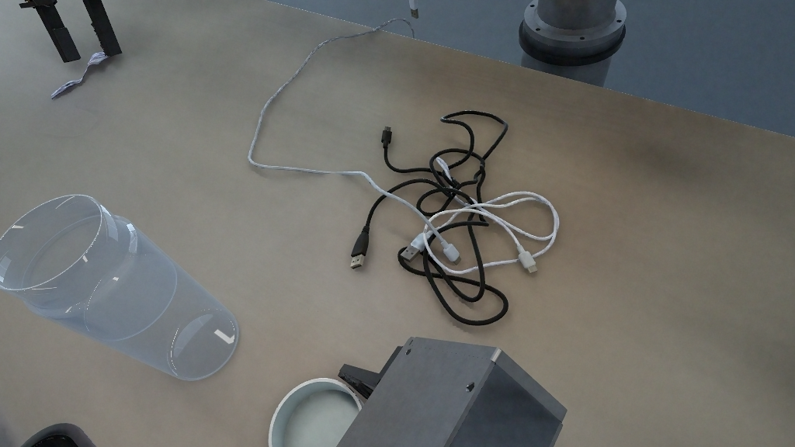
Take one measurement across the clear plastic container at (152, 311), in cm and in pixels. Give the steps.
Actual span ≈ 17.3 cm
Edge pixels: (13, 224), (229, 359)
Span in pixels = √((229 − 13)² + (359 − 224)²) = 255 px
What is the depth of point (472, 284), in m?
0.37
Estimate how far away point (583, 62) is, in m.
0.58
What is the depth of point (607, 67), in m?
0.62
